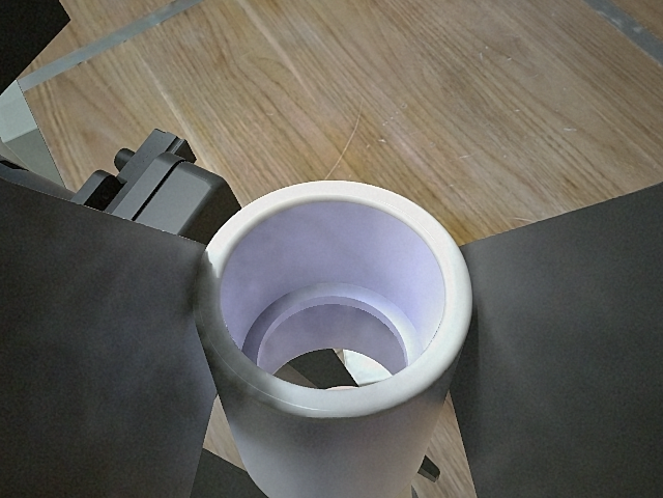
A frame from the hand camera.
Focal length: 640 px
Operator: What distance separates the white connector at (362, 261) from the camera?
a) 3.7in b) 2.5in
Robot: a) 3.7in
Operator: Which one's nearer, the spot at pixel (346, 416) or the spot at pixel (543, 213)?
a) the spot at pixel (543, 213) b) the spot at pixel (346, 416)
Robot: b) the spot at pixel (346, 416)
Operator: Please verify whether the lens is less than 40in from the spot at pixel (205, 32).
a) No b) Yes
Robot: b) Yes
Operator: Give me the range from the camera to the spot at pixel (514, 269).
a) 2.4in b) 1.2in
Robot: a) 2.4in
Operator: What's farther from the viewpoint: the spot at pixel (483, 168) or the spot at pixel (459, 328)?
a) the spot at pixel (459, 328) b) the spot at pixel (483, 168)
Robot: b) the spot at pixel (483, 168)
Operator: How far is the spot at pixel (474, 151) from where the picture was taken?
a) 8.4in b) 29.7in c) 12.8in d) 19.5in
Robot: d) 19.5in
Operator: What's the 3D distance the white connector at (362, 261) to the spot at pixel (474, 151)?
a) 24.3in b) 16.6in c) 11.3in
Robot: b) 16.6in
